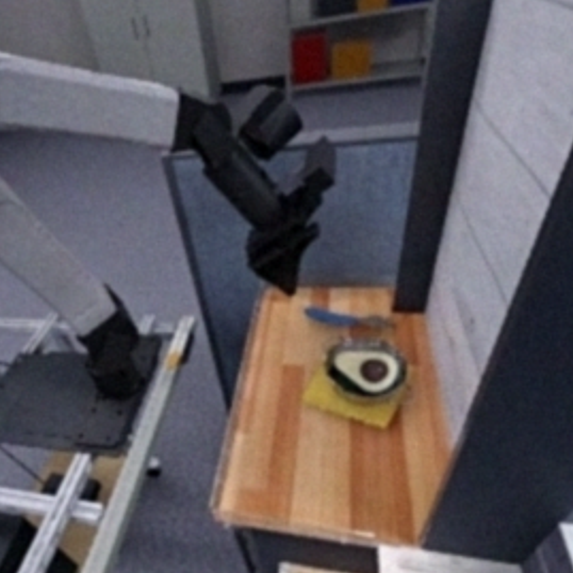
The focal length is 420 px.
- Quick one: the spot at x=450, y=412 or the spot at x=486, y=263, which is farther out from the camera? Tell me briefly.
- the spot at x=450, y=412
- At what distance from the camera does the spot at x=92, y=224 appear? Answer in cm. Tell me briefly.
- Depth: 223.0 centimeters.
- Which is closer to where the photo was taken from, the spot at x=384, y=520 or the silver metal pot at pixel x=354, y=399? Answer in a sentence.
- The spot at x=384, y=520 is closest.
